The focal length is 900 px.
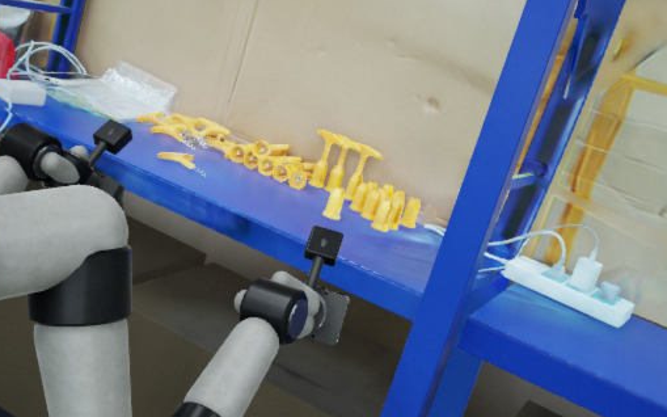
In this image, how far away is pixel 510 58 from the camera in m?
1.234

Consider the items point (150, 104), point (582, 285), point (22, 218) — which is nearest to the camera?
point (22, 218)

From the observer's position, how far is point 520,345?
1.311 metres

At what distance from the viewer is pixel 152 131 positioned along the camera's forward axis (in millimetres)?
1838

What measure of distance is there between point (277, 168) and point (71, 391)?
3.516ft

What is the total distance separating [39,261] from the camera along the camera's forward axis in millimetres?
695

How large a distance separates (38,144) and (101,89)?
892mm

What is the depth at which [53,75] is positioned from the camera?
6.504ft

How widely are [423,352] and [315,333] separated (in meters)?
0.239

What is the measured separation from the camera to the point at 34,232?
2.268 ft

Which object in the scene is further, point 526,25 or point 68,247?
point 526,25

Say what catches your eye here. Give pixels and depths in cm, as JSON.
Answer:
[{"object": "clear plastic bag", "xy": [127, 95], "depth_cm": 202.2}, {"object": "white power strip", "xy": [535, 272], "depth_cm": 159.3}, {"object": "bell-shaped cap", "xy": [337, 197], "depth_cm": 162.8}]

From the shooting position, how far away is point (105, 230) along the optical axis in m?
0.741

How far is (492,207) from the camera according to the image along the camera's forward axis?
1.268m

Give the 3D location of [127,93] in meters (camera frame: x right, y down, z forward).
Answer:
(-0.468, -0.261, 2.030)

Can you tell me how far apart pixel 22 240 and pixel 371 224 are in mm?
1030

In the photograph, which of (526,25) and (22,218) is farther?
(526,25)

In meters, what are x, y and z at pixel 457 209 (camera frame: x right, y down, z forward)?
(0.177, 0.001, 1.289)
